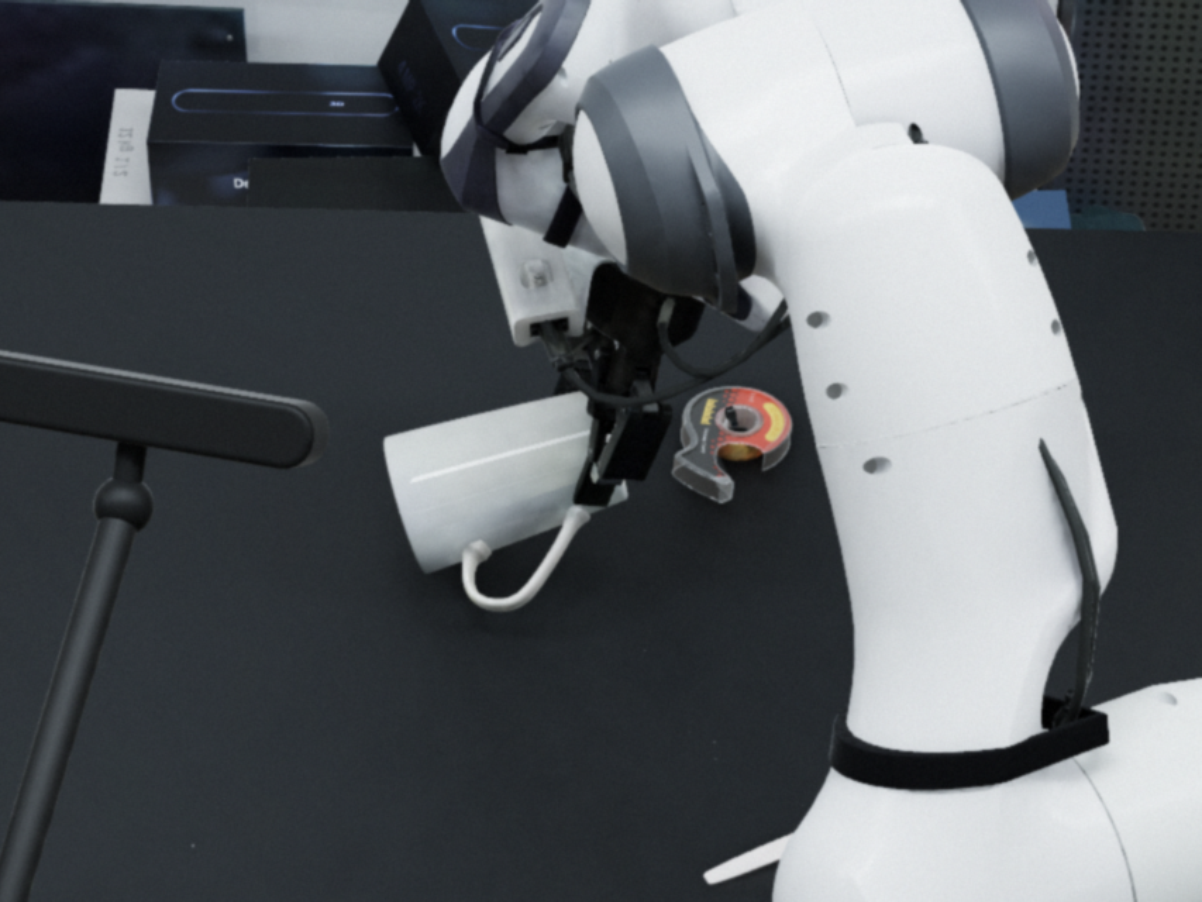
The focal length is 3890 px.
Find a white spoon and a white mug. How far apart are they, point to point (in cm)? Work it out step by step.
White spoon: pixel (763, 859), depth ≈ 216.6 cm
White mug: pixel (457, 506), depth ≈ 227.0 cm
Gap in the image plane ≈ 25.9 cm
Depth gap = 227.0 − 216.6 = 10.4 cm
Distance = √(gap in the image plane² + depth gap²) = √(25.9² + 10.4²) = 27.9 cm
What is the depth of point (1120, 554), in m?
2.35
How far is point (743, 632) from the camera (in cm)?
230.7
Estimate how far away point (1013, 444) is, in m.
1.55
